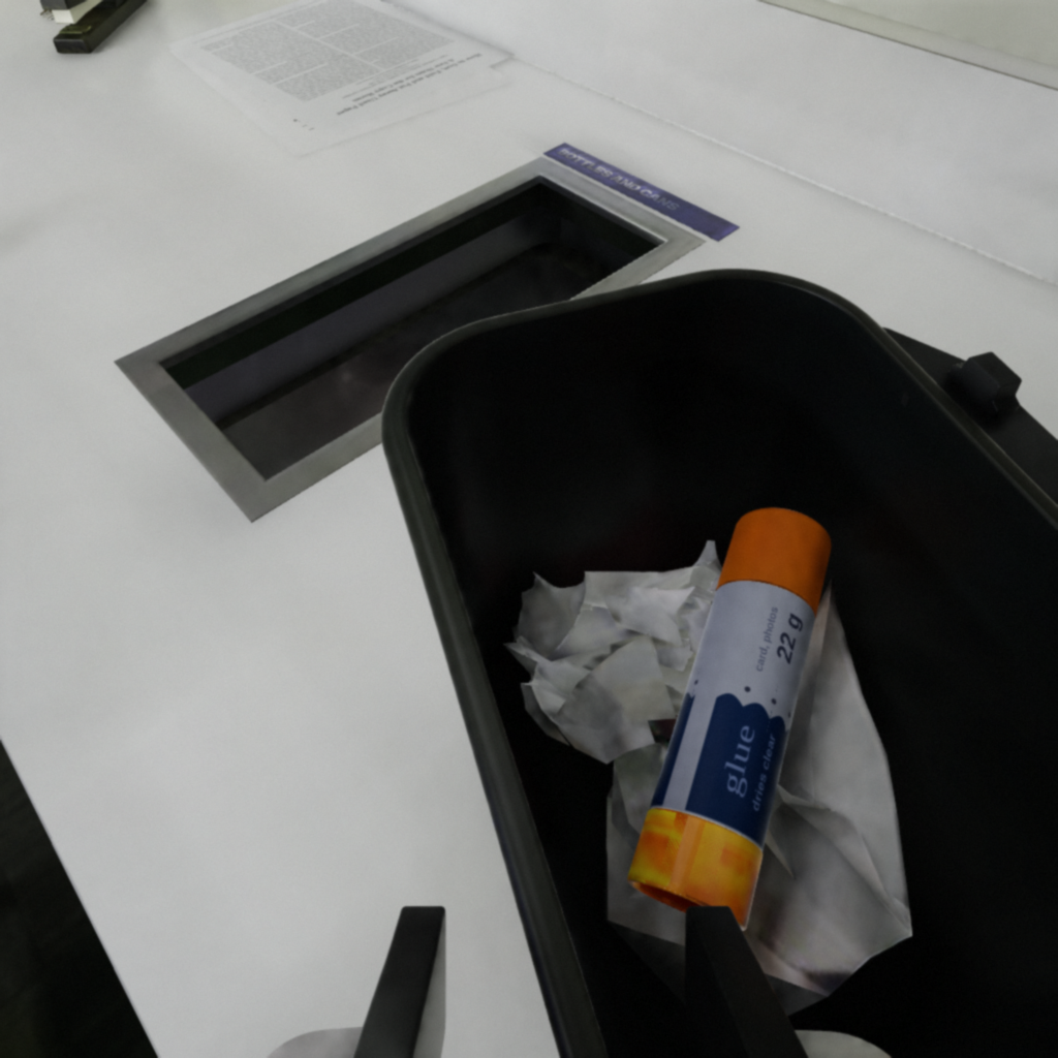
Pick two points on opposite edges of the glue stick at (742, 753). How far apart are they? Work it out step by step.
Real size ≈ 2.6 cm
Edges: (672, 732), (782, 765)
Apparent size = √((782 − 672)² + (765 − 732)²) = 115 px
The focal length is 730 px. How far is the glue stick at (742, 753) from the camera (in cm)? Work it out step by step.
Depth = focal length × real size / apparent size = 730 × 2.6 / 115 = 16.5 cm
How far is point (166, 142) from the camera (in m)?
0.602
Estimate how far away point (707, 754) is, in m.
0.167
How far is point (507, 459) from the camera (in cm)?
22.1
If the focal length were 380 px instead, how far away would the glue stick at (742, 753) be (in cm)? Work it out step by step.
Depth = focal length × real size / apparent size = 380 × 2.6 / 115 = 8.6 cm
